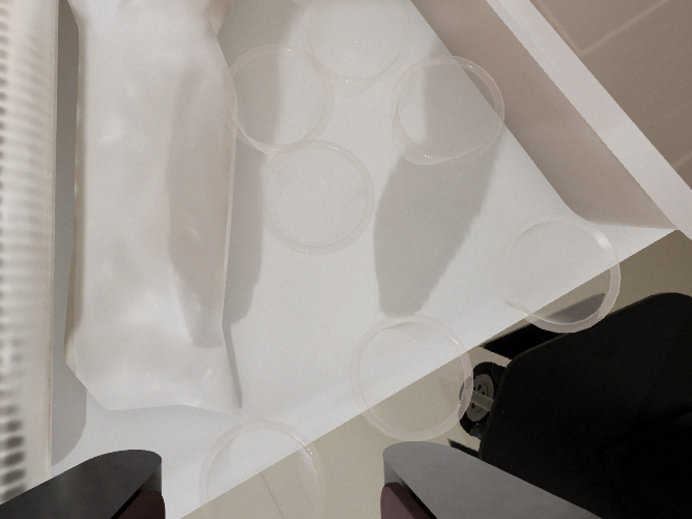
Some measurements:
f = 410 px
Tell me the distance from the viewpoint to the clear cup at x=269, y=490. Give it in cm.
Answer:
17.3 centimetres.
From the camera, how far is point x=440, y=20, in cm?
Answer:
18.9 centimetres.
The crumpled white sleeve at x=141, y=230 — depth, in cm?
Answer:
15.6 centimetres.
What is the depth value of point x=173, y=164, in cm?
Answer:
15.6 centimetres.
